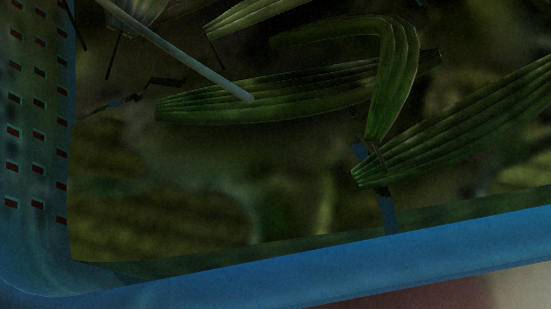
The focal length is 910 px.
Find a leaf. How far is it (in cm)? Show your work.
Position in the image: (467, 122)
Edge pixels: (471, 94), (497, 143)
Span in the image = sqrt((497 - 471)**2 + (143 - 94)**2) = 55 px
Actual span ~ 1.5 cm
Distance = focal length * actual span / span in the image = 910 * 1.5 / 55 = 24.8 cm
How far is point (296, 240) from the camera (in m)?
0.236
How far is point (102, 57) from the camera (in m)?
0.271
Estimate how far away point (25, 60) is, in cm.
26.2
